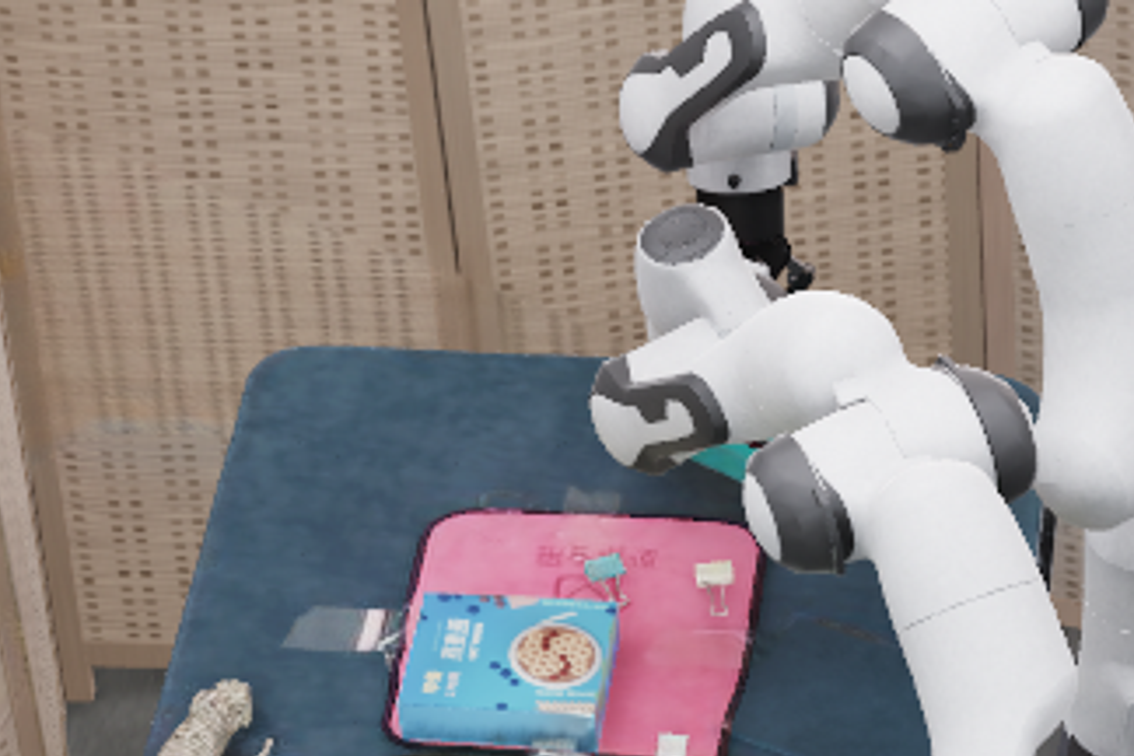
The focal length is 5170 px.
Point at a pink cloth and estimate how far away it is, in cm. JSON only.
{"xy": [694, 705], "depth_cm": 428.4}
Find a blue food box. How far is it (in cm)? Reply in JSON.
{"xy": [516, 694], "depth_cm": 425.0}
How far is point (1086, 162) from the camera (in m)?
3.856
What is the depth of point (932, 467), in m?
3.666
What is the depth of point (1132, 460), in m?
3.923
